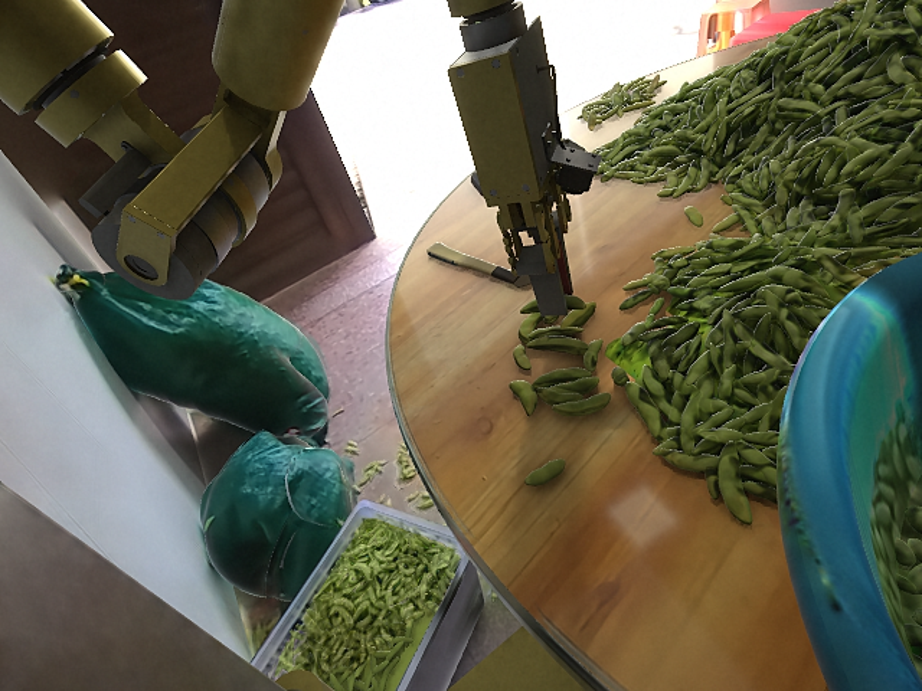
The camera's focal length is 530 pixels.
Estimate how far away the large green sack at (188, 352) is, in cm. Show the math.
True size: about 35.8 cm
Opposite edges: (171, 402), (213, 282)
Size in pixels = sqrt((213 - 171)^2 + (402 - 282)^2) = 127 px
Distance from the camera = focal length * true size / size in pixels = 530 * 35.8 / 127 = 149.4 cm
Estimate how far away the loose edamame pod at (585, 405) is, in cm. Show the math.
True size: about 4.1 cm
Opposite edges: (559, 413), (610, 399)
Size in pixels = sqrt((610 - 559)^2 + (413 - 399)^2) = 53 px
Distance from the camera = focal length * true size / size in pixels = 530 * 4.1 / 53 = 41.0 cm
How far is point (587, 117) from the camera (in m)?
0.883
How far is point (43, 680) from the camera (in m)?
0.111
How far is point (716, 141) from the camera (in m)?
0.631
